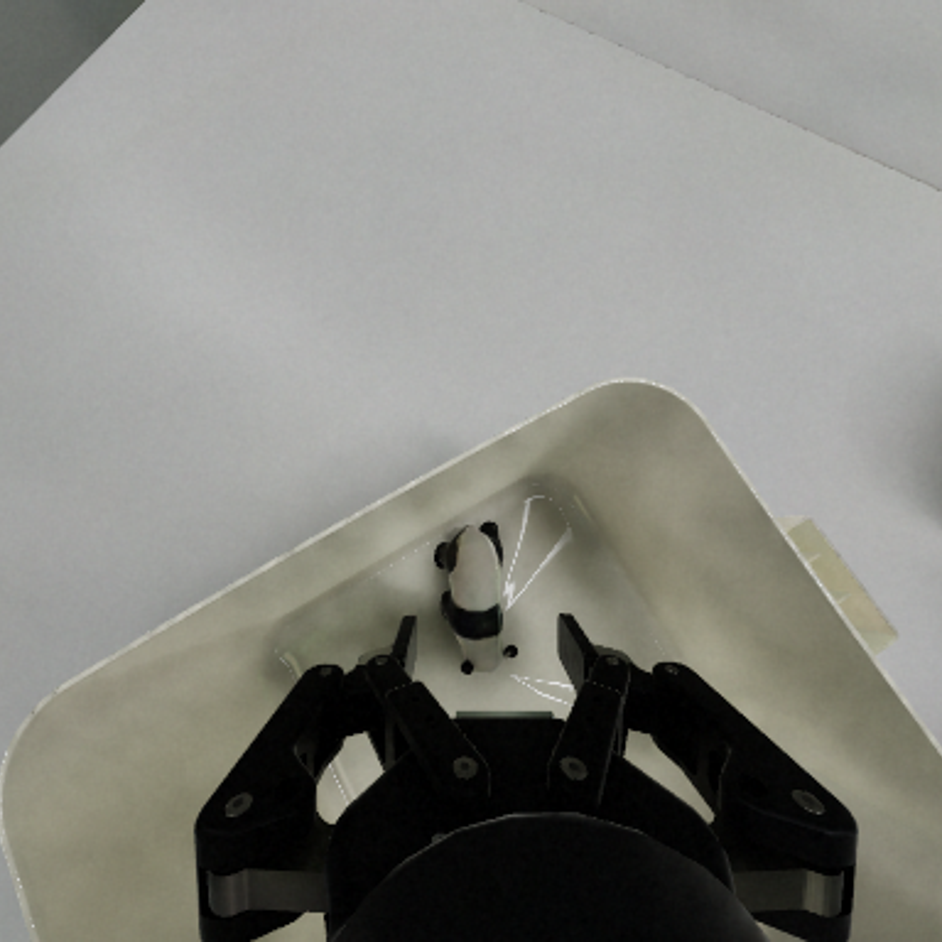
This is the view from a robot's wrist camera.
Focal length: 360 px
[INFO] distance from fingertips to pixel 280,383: 8.7 inches
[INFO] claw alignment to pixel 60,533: left: 11.3 inches, up: 1.3 inches
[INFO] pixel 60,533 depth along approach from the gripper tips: 2.6 inches
